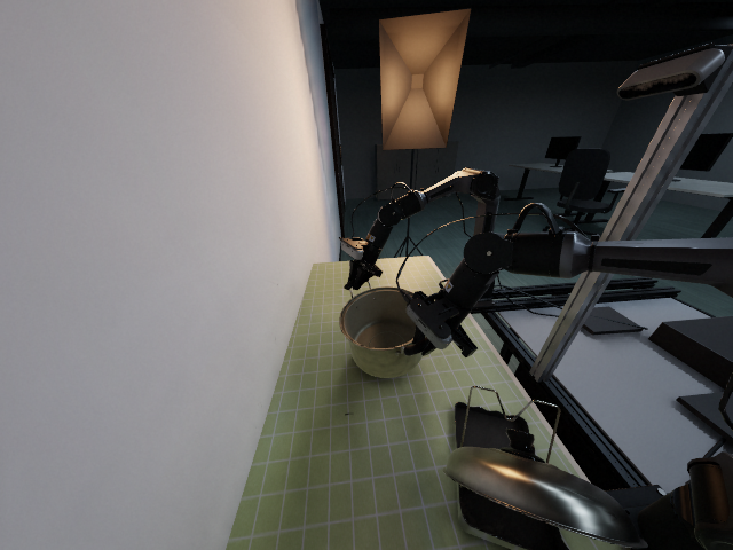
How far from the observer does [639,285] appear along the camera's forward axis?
897mm

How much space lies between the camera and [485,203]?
629 millimetres

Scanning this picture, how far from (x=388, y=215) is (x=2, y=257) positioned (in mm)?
554

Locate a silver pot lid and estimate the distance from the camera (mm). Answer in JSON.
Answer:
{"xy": [503, 482], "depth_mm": 259}

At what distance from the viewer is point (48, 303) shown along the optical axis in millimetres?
166

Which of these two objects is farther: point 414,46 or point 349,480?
point 414,46

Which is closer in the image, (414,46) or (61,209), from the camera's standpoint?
(61,209)

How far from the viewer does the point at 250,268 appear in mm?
478

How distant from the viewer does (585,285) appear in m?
0.44

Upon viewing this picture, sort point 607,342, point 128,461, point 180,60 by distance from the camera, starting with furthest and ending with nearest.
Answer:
point 607,342
point 180,60
point 128,461

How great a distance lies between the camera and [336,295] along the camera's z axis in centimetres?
90.1

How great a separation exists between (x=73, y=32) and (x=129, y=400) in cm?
33.3

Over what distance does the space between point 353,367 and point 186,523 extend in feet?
1.27

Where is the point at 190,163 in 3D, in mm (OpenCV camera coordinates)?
(-254, -161, 323)

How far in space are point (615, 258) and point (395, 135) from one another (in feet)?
6.05

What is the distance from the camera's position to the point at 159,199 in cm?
26.7

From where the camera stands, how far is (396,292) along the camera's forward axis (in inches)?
25.47

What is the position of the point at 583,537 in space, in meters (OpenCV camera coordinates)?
(0.328, 0.397, 0.338)
